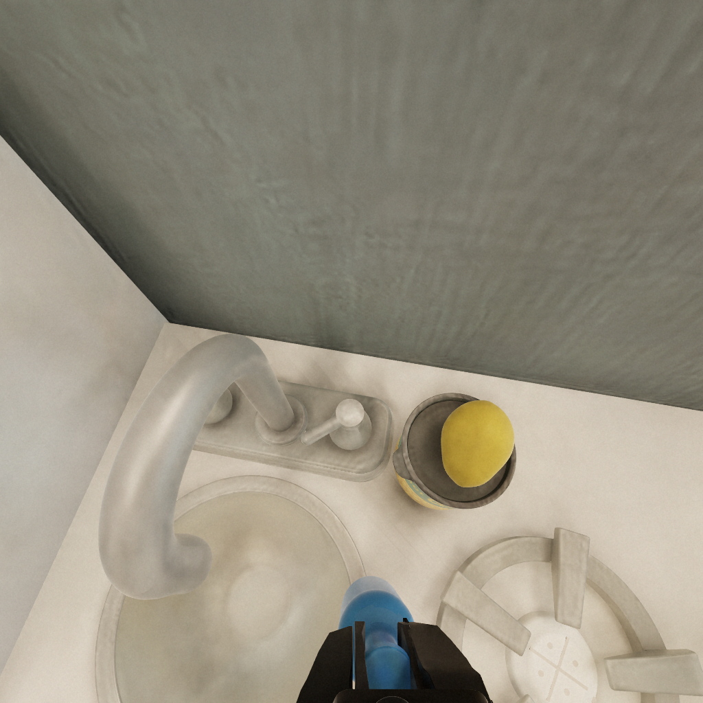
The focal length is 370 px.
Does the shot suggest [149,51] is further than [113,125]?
No

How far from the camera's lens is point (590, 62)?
102mm

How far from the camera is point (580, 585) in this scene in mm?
209

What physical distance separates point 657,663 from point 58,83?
1.261 feet

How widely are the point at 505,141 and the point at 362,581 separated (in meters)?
0.20

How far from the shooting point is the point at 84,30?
0.392 ft

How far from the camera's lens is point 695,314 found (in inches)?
7.31

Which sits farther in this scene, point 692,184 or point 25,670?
point 25,670

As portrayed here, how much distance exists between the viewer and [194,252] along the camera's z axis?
0.715 ft

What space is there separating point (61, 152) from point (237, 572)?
287 mm

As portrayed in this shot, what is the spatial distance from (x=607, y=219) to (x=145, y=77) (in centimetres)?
18.1

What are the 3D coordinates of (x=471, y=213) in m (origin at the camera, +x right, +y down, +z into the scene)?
(0.051, -0.059, 0.156)

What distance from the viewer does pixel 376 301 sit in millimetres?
228

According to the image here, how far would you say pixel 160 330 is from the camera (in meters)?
0.31

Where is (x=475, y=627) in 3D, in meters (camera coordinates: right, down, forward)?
(0.074, 0.165, 0.219)

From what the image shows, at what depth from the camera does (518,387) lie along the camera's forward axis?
0.28 m

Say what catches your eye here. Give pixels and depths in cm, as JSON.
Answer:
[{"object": "yellow lemon", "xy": [478, 454], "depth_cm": 17.5}, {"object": "spout", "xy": [158, 469], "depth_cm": 10.2}, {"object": "tap handle", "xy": [345, 427], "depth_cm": 21.8}]

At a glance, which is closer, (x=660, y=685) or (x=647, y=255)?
(x=647, y=255)
